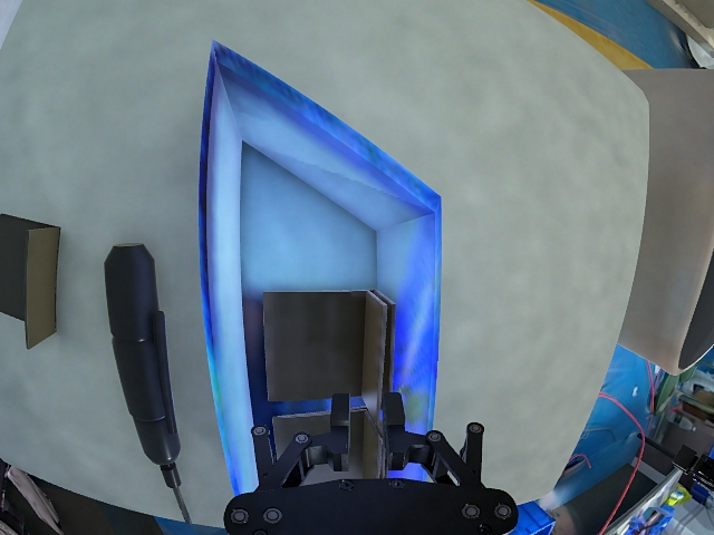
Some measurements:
Which is the closer of the two, point (470, 288) or the black power screwdriver at (131, 352)?
The black power screwdriver at (131, 352) is closer.
Need the farther of point (443, 165) and point (415, 418) from the camera.
That would be point (443, 165).
How far back from the lens is the bracket at (335, 344)?
The bracket at (335, 344) sits about 22.5 centimetres away.
